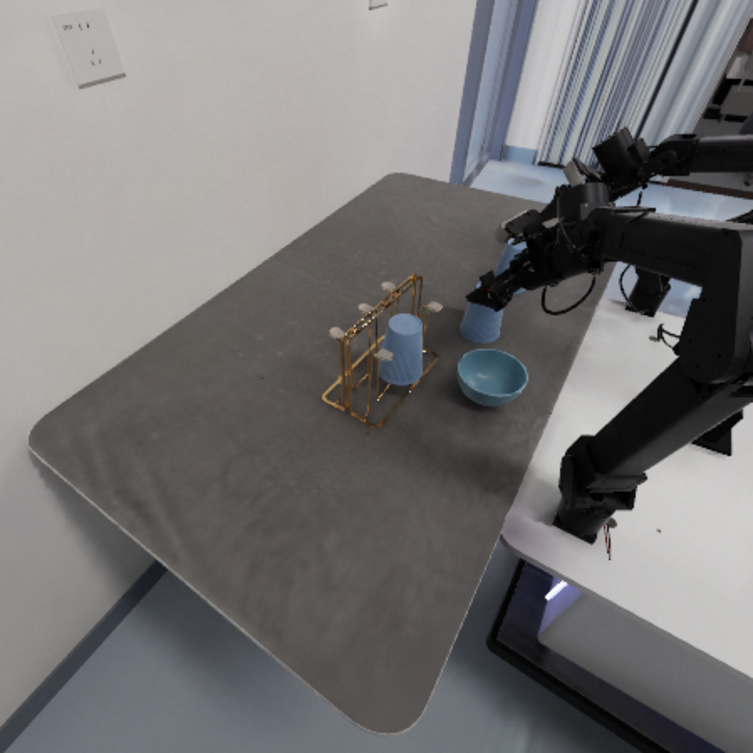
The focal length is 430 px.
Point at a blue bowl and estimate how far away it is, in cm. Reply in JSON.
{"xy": [492, 378], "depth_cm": 82.6}
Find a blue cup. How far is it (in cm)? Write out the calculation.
Location: (406, 331)
Endpoints: (400, 314), (400, 385)
Size in pixels = 385 - 314 = 71 px
True size ~ 12.7 cm
Depth = focal length * true size / size in pixels = 430 * 12.7 / 71 = 76.9 cm
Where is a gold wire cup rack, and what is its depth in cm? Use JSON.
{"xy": [366, 311], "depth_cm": 77.0}
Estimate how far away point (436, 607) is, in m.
0.564
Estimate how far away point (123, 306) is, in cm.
87.4
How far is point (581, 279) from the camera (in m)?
1.057
